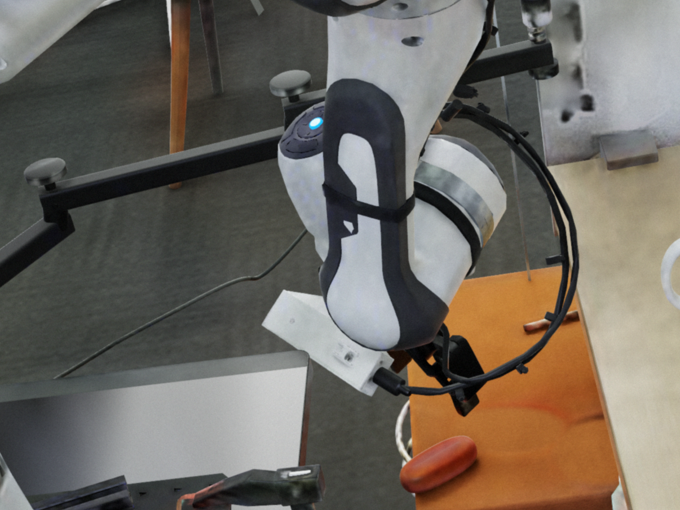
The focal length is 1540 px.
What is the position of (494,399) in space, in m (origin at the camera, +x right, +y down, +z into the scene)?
(0.160, 0.150, 1.591)

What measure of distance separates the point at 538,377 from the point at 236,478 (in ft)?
2.120

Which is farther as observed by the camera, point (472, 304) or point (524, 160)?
point (472, 304)

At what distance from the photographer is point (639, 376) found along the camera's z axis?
1.233 metres

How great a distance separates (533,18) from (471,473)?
0.455m

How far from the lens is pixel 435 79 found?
1017 millimetres

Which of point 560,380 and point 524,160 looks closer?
point 524,160

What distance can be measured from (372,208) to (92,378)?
299mm

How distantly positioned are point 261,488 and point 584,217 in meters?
0.542

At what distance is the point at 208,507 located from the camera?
103.7cm

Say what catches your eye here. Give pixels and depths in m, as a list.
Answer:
- white mug [679,302]: 1.225 m
- reddish rounded capsule [447,457]: 1.497 m

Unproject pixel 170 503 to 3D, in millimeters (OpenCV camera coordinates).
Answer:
(-117, 172, 1061)

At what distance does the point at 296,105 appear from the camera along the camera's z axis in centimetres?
134.2

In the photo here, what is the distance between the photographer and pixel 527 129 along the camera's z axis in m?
3.185

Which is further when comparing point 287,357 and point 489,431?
point 489,431

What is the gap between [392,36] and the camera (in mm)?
992

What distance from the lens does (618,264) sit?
53.89 inches

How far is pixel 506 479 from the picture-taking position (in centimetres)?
148.6
